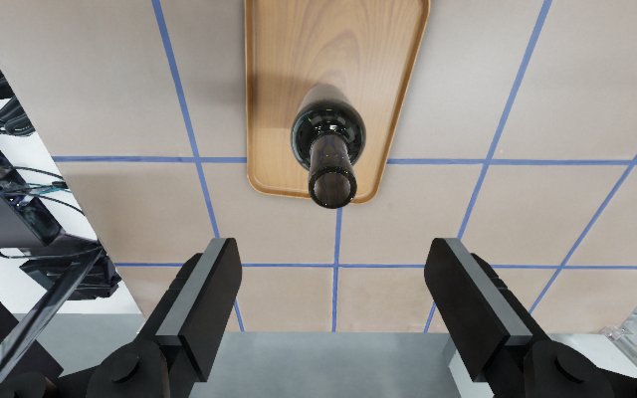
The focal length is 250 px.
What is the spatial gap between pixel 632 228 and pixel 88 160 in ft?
3.254

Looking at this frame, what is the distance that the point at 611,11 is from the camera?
0.303 m

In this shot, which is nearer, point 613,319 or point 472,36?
point 472,36

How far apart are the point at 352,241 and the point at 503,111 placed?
32.2cm

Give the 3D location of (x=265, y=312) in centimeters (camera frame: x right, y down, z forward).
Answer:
(-13.2, 28.2, 61.0)

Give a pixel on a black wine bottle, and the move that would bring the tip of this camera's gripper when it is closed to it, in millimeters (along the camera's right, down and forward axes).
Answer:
(325, 135), offset (0, -70, 97)

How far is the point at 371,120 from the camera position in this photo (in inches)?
14.53

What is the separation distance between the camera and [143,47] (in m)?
0.326

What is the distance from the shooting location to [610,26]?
0.311 metres

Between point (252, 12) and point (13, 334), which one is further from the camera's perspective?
point (13, 334)

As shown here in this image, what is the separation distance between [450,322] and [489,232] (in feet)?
1.623

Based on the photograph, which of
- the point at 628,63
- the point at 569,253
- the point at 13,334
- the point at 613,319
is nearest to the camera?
the point at 628,63

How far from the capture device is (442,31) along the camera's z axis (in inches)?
12.40

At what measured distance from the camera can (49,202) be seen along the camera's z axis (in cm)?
54.7

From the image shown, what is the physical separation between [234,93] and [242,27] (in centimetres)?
8.1

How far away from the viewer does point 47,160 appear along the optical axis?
49.7cm

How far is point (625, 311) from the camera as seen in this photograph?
596mm

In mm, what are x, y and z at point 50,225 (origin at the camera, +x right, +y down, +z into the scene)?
(-605, 60, 555)
